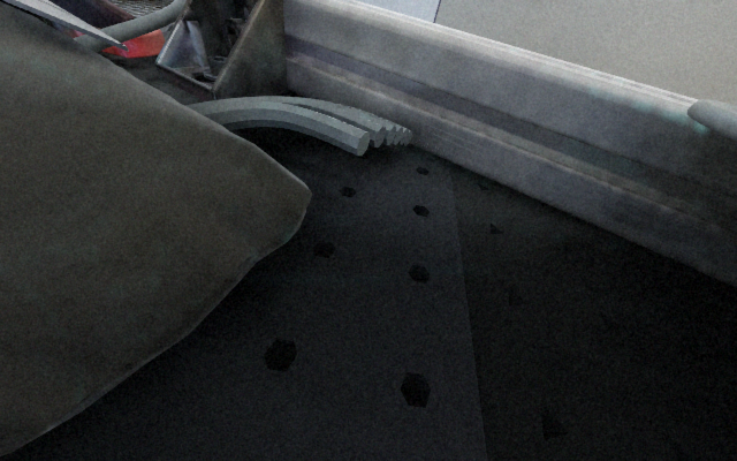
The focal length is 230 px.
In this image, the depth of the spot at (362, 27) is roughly 8.8 cm.
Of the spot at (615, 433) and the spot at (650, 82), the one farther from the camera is the spot at (650, 82).
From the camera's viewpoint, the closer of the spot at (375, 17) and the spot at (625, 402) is the spot at (625, 402).
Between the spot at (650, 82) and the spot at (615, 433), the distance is 110.9 cm.
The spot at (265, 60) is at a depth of 10.3 cm.
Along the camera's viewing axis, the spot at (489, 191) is 9.4 cm out.
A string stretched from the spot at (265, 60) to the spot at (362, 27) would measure 4.6 cm.
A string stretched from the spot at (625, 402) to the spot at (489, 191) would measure 6.9 cm.
